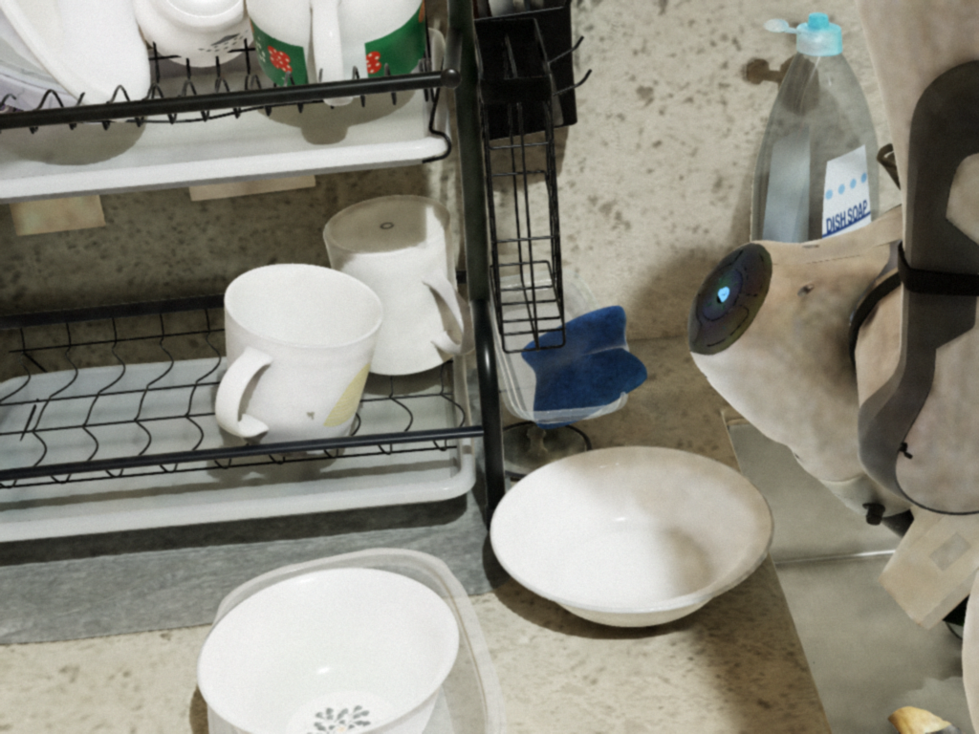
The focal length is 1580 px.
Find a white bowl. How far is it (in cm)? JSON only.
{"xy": [275, 641], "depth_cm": 94.6}
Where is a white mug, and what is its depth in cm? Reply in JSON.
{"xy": [303, 342], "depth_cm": 113.7}
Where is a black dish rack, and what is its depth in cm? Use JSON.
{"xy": [523, 57], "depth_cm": 112.3}
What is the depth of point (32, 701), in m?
0.981
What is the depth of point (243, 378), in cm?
101.8
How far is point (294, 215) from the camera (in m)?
1.254
